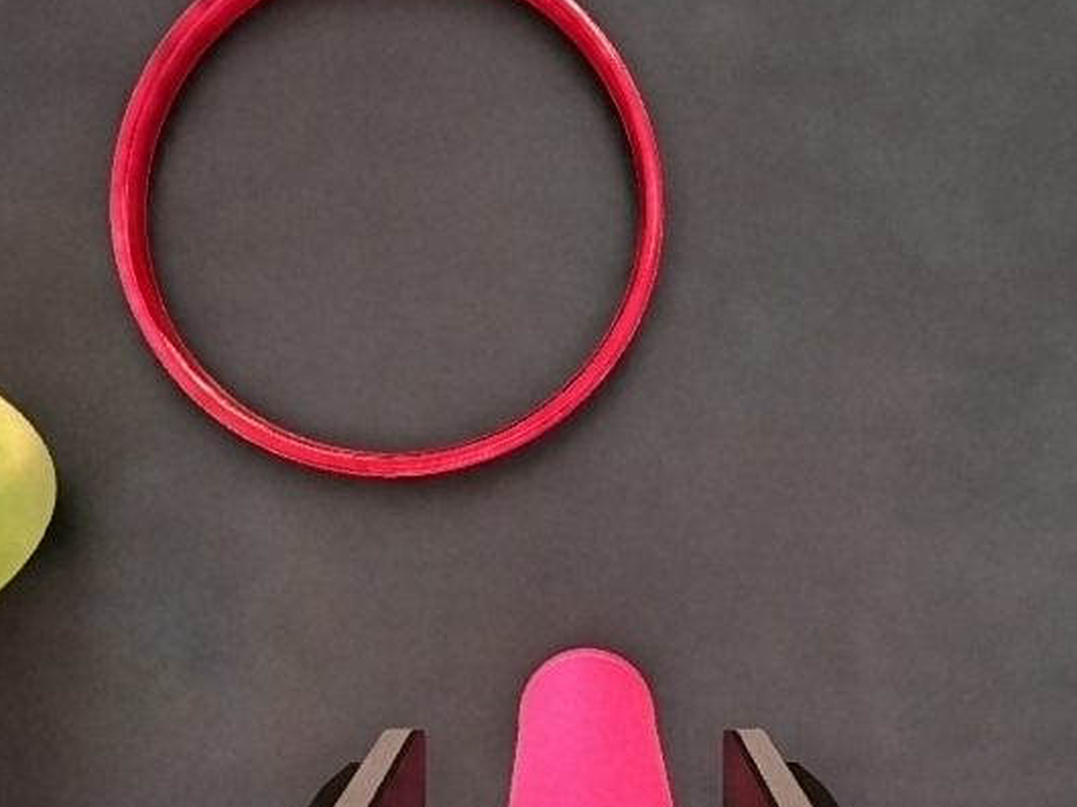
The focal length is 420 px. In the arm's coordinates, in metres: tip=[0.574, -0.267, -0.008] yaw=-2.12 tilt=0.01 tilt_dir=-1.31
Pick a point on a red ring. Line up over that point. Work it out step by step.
Red ring: pixel (206, 27)
Where the gripper would land: (574, 706)
Offset right in the picture ≈ -0.089 m
Offset up in the picture ≈ 0.164 m
Picture right, in the arm's axes = (cos(yaw), sin(yaw)) = (cos(-2.12), sin(-2.12)) = (-0.522, -0.853)
Picture up, in the arm's axes = (-sin(yaw), cos(yaw)) = (0.853, -0.522)
Move = offset right · picture right + offset up · picture up = -0.089 · (-0.522, -0.853) + 0.164 · (0.853, -0.522) = (0.186, -0.010) m
Goal = tip + move = (0.574, -0.267) + (0.186, -0.010) = (0.760, -0.277) m
Distance to move = √(0.186² + (-0.010)²) = 0.186 m
Lined up to begin with (within 0.02 m)? 0.186 ≥ 0.02, so no
